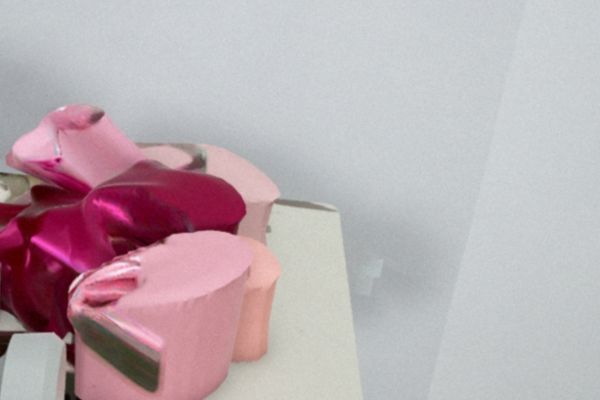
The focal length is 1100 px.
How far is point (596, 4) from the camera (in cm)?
88.5
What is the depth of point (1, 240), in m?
0.711
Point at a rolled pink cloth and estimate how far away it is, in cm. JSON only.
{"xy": [144, 351], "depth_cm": 63.4}
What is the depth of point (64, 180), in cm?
74.6
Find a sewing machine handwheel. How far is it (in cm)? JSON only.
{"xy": [24, 379], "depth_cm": 53.4}
